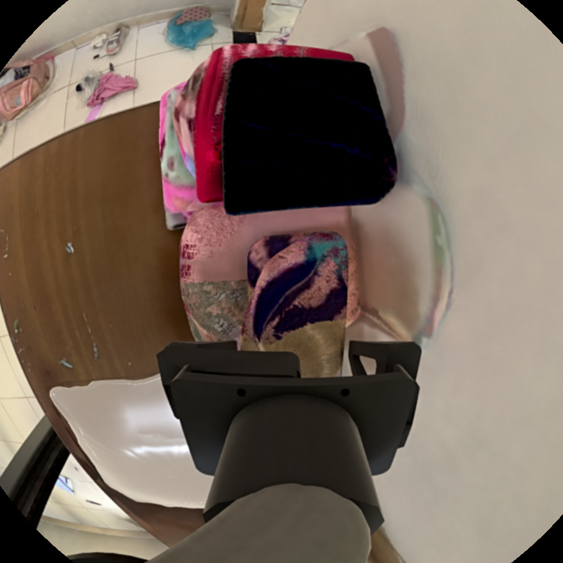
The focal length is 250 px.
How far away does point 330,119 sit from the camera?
0.149 meters

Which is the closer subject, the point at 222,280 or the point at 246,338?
the point at 246,338

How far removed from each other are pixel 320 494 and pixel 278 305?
125 millimetres

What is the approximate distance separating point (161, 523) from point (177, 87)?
2.840ft

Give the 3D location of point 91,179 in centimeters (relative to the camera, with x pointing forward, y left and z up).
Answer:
(24.7, 26.2, 13.8)

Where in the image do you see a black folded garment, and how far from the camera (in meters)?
[304, 140], 0.147 meters

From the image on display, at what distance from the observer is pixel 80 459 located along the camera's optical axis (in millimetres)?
291

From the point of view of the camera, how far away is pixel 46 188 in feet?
0.746

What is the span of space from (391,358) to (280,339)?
0.250 feet

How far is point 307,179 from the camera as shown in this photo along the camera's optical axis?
0.500ft

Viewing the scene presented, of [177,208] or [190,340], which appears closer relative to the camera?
[177,208]

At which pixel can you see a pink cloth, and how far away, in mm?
[108,82], 662 mm

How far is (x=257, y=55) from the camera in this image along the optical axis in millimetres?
144

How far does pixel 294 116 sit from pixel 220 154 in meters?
0.058

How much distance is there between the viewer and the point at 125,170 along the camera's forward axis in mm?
259

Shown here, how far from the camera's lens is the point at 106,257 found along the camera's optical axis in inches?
10.70

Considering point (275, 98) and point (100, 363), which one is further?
point (100, 363)

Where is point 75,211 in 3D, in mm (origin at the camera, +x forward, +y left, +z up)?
(248, 287, 94)

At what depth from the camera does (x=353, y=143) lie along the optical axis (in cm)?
15.4
